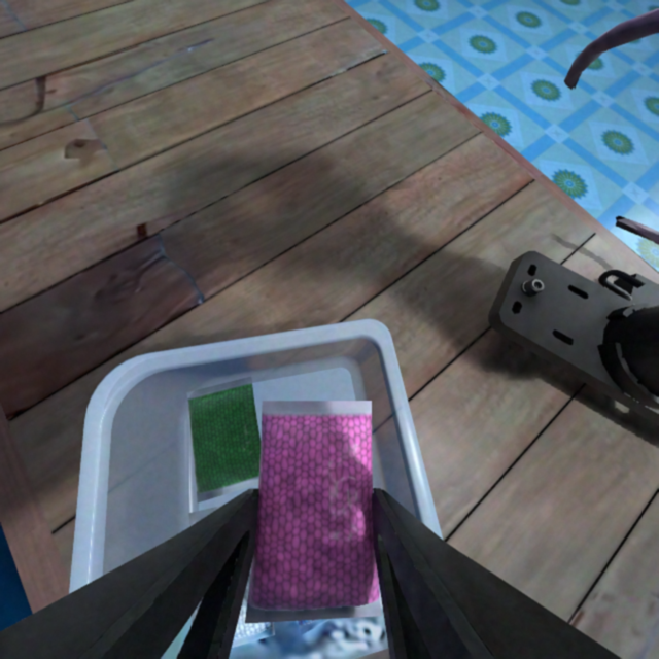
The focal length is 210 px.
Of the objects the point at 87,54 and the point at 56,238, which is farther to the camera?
the point at 87,54

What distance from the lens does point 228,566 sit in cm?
6.2

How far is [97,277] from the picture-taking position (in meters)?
0.175

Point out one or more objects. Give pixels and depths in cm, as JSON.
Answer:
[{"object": "green bead packet", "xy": [237, 442], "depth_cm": 13.7}, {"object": "pink bead packet", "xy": [339, 580], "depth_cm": 6.9}]

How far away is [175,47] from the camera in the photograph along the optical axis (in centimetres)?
24.9

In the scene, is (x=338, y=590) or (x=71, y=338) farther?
(x=71, y=338)

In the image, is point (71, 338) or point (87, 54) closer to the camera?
point (71, 338)

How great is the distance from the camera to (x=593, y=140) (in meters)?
0.728

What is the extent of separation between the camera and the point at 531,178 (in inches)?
8.98

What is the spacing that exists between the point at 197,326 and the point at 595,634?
1.120ft

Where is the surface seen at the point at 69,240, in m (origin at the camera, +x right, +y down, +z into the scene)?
(-0.225, -0.077, 0.181)

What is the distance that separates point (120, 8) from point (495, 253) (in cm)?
53.5

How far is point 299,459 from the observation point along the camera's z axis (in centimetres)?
7.4

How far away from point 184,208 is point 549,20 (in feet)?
5.803

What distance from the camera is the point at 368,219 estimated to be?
8.01 inches

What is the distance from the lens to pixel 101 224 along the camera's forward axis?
0.187 meters

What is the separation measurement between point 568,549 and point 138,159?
0.480 meters

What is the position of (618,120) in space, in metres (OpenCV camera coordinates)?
(1.046, -0.755, 0.761)
